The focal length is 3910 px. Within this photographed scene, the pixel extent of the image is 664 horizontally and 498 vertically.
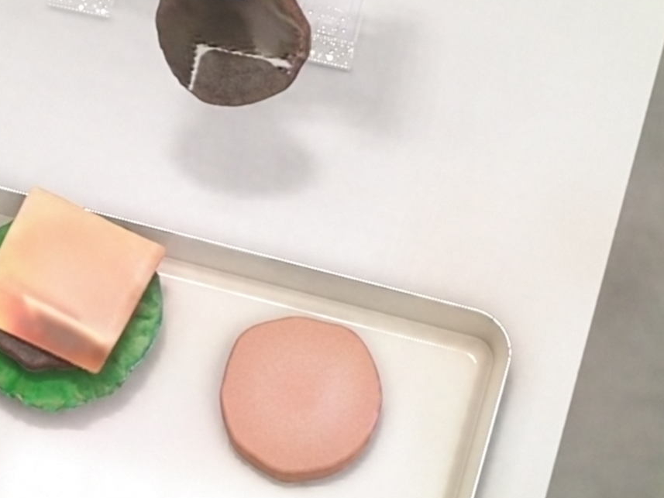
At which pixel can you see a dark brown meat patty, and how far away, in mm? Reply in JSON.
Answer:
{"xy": [208, 29], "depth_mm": 2200}

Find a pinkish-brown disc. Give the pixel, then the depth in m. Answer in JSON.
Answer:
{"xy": [329, 404], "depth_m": 2.235}

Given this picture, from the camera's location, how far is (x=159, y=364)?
226.1cm

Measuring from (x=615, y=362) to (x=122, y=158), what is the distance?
839 mm

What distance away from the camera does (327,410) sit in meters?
2.23

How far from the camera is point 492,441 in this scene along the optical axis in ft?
7.38

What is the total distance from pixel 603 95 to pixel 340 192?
0.17 meters

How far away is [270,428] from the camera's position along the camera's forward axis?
7.317ft

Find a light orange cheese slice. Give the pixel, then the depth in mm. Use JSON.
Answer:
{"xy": [61, 290], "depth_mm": 2232}

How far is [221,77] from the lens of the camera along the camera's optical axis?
221.6cm

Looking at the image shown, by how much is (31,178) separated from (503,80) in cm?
28.6

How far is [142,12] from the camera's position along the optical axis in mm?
2341

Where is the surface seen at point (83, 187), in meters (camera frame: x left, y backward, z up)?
(0.146, -2.301, 0.036)

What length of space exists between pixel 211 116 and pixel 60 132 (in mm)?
90

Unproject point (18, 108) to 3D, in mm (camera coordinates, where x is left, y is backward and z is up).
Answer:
(186, -2319, 84)

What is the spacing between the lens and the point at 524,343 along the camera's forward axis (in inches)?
89.41

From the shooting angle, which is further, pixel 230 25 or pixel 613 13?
pixel 613 13

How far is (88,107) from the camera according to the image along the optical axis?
7.609 ft
